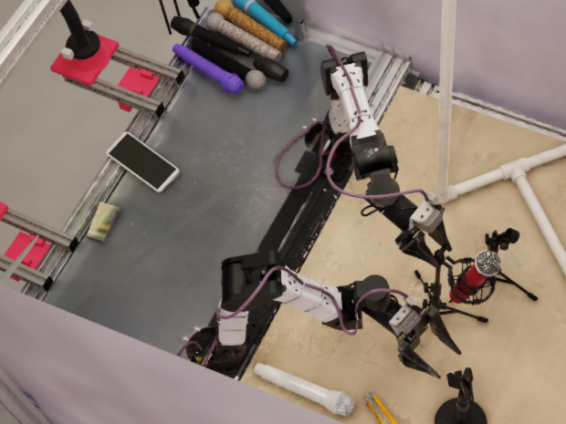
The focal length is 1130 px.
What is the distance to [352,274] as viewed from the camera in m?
2.596

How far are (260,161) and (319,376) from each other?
57.8 cm

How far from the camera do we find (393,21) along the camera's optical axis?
276.0cm

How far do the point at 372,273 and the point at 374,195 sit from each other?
553 millimetres

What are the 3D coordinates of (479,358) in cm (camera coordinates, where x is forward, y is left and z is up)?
(246.5, -43.1, -32.2)

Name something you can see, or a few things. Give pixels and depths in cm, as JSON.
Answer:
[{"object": "purple microphone", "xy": [189, 56], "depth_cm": 290.8}, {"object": "white pipe stand", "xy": [448, 5], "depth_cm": 201.1}, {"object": "golden microphone", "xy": [241, 21], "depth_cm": 293.9}, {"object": "red microphone", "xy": [476, 274], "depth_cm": 217.6}, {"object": "black tripod stand", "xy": [437, 290], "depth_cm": 238.6}, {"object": "white phone", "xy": [123, 156], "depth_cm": 280.3}]

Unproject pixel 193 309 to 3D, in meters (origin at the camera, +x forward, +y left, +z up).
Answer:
(2.588, 0.205, -0.225)

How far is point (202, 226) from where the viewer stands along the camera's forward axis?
269.3 centimetres

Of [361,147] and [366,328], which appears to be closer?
[361,147]

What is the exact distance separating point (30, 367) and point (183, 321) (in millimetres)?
613

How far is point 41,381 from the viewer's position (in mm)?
2065

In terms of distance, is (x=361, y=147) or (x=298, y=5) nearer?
(x=361, y=147)

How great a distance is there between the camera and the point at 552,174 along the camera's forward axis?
8.761 feet

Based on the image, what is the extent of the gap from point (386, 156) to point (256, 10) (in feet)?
2.916

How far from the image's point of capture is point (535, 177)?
2672 mm

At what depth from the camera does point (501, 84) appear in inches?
108.53

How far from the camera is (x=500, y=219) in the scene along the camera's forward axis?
8.618 feet

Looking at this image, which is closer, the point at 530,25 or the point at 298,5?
the point at 530,25
